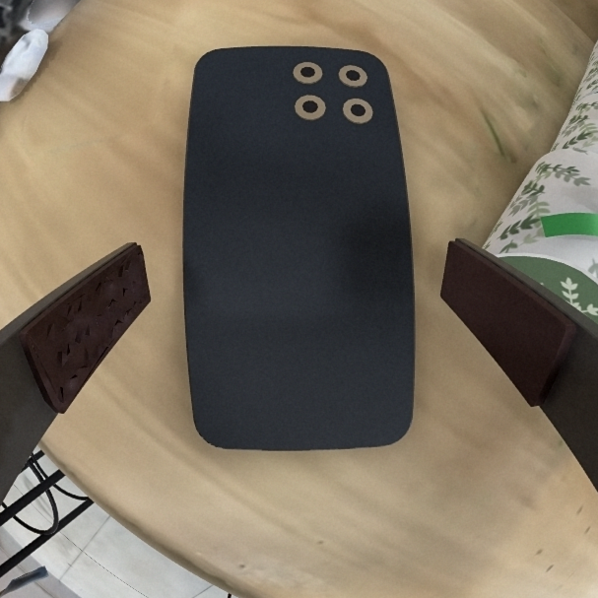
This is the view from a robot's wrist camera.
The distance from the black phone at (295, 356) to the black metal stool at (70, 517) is 106.0 centimeters.
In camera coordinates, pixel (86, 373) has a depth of 6.0 centimeters.
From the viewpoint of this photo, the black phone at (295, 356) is 11.5 centimeters away.
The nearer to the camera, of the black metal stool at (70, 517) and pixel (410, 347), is pixel (410, 347).
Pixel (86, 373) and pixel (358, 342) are 8.9 centimeters apart.
